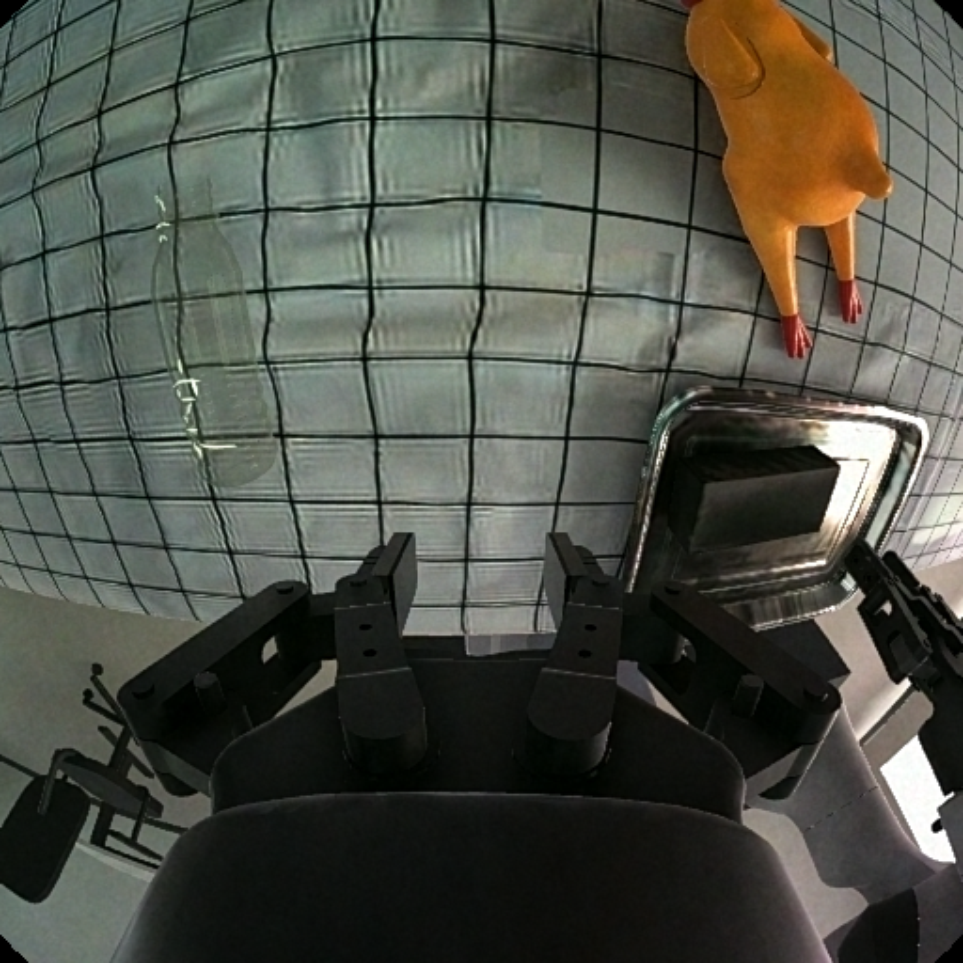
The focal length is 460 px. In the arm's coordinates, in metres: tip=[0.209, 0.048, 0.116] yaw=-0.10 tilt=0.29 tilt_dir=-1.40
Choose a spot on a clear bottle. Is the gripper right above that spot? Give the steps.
Clear bottle: pixel (200, 375)
Spot straight below the gripper: (467, 454)
Error right in the image ≈ -0.107 m
Error up in the image ≈ 0.062 m
Image right, in the arm's axes = (cos(yaw), sin(yaw)) = (cos(-0.10), sin(-0.10)) = (0.995, -0.100)
Image up, in the arm's axes = (-sin(yaw), cos(yaw)) = (0.100, 0.995)
Move = error right × image right + error up × image up = -0.107 × (0.995, -0.100) + 0.062 × (0.100, 0.995) = (-0.100, 0.072) m
Target = tip + move = (0.209, 0.048) + (-0.100, 0.072) = (0.109, 0.120) m
Length of the move = √((-0.100)² + 0.072²) = 0.123 m
Lined up (within 0.02 m)? 0.123 ≥ 0.02, so no
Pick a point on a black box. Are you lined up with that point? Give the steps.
Black box: pixel (711, 486)
Spot straight below the gripper: (467, 454)
Error right in the image ≈ 0.119 m
Error up in the image ≈ -0.005 m
Image right, in the arm's axes = (cos(yaw), sin(yaw)) = (cos(-0.10), sin(-0.10)) = (0.995, -0.100)
Image up, in the arm's axes = (-sin(yaw), cos(yaw)) = (0.100, 0.995)
Move = error right × image right + error up × image up = 0.119 × (0.995, -0.100) + (-0.005) × (0.100, 0.995) = (0.118, -0.017) m
Target = tip + move = (0.209, 0.048) + (0.118, -0.017) = (0.327, 0.031) m
Length of the move = √(0.118² + (-0.017)²) = 0.119 m
Lined up (within 0.02 m)? 0.119 ≥ 0.02, so no
